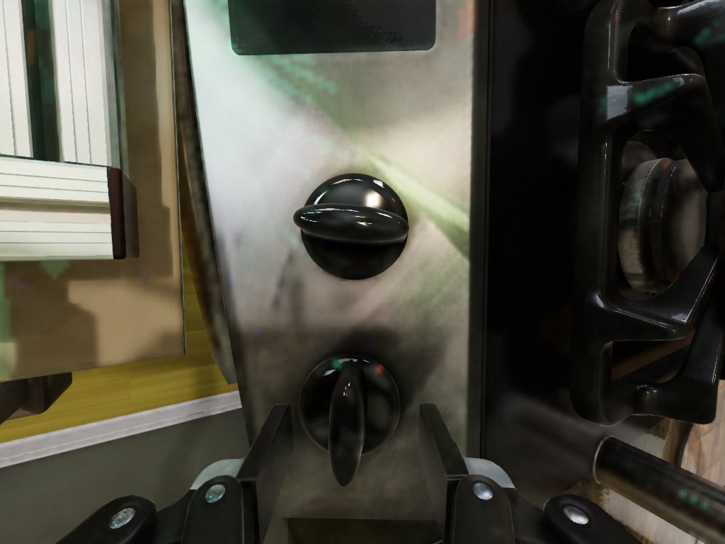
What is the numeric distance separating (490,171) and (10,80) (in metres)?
0.191

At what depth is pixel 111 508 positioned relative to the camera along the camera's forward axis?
6.7 cm

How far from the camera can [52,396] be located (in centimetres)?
16.9

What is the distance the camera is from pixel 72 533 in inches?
2.43

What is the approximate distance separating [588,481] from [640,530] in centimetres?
13.9

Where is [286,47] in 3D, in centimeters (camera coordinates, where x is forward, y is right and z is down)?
(12.6, -3.3, -9.7)

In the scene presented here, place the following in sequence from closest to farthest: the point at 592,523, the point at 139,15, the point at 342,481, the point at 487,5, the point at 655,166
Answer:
the point at 592,523 < the point at 342,481 < the point at 487,5 < the point at 139,15 < the point at 655,166

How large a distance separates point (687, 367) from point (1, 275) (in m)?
0.347

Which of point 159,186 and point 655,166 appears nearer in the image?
point 159,186

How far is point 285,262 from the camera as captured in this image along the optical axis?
0.133 metres

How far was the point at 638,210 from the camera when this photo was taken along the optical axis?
0.181 m

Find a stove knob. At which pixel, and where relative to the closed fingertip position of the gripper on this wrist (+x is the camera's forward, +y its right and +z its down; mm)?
[331, 222], offset (-18, -8, -78)

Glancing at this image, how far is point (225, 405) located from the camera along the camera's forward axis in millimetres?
879

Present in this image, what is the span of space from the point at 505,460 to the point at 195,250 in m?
0.264

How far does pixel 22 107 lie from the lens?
0.107 metres

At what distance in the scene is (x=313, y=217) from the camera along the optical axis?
0.103 metres

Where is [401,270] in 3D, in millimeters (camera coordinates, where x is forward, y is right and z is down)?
(132, 17, 0)

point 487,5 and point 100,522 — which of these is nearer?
point 100,522
